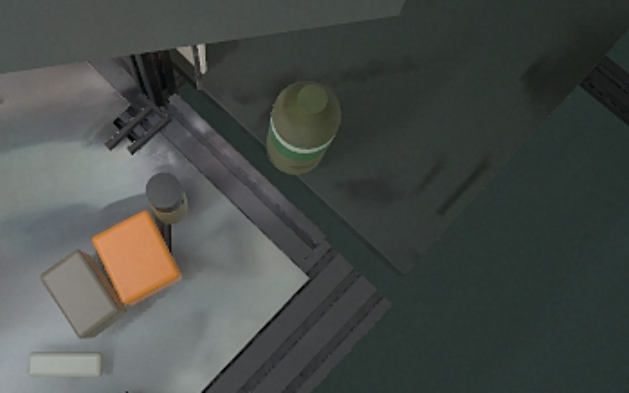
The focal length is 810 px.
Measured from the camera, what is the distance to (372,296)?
0.819 meters

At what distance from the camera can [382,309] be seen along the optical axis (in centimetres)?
80.9

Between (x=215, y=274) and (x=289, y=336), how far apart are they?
92 millimetres

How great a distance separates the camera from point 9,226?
0.781 metres

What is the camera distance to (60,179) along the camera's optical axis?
0.794 m

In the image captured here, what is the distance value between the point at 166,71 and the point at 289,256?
219 millimetres

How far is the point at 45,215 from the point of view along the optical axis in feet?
2.580

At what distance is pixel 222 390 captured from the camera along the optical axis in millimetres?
780

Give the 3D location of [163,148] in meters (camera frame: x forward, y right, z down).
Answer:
(0.810, -0.155, -0.048)

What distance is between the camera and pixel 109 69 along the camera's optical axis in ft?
2.683

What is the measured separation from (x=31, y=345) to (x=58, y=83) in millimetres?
266

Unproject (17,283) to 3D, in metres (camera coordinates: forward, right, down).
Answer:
(0.773, -0.294, 0.087)

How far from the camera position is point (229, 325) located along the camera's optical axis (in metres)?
0.790

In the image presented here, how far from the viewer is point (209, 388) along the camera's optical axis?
2.557ft

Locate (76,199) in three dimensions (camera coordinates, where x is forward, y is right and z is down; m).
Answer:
(0.792, -0.240, 0.003)

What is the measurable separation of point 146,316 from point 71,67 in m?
0.269
